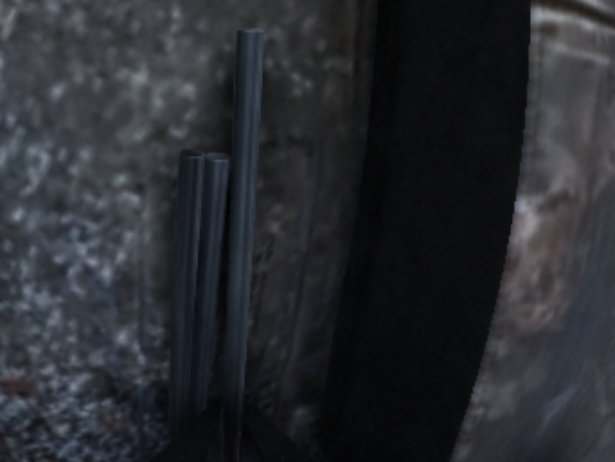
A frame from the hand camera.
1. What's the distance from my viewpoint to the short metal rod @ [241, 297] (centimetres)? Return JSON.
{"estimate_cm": 12.8}
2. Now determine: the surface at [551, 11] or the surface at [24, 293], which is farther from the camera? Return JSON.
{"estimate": "surface at [24, 293]"}
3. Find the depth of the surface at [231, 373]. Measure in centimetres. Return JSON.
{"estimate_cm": 14.1}
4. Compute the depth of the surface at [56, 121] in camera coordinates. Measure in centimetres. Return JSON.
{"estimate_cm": 10.3}
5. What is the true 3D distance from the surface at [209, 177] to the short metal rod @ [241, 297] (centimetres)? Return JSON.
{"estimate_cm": 3.5}
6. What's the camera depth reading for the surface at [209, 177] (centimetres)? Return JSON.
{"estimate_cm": 11.1}
